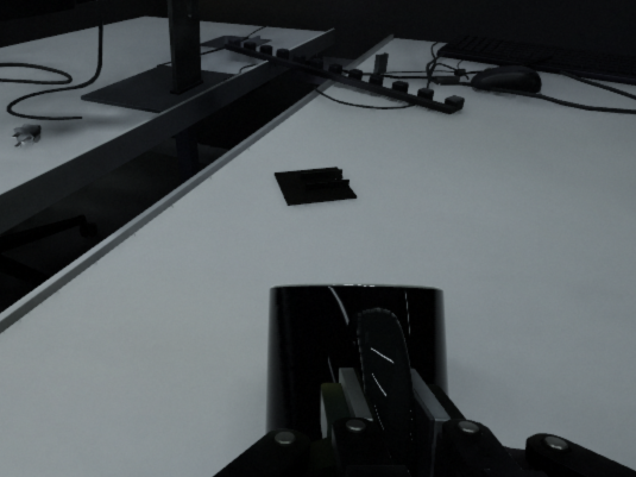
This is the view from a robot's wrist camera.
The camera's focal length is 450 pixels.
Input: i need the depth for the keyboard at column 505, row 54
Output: Roughly 39.8 in from the viewpoint.
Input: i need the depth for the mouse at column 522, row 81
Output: Roughly 32.1 in from the viewpoint.
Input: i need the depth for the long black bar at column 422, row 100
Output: Roughly 29.2 in from the viewpoint.
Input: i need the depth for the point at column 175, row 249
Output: Roughly 15.5 in from the viewpoint.
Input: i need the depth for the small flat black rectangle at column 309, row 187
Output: Roughly 19.3 in from the viewpoint.
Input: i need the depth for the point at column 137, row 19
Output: Roughly 53.4 in from the viewpoint.
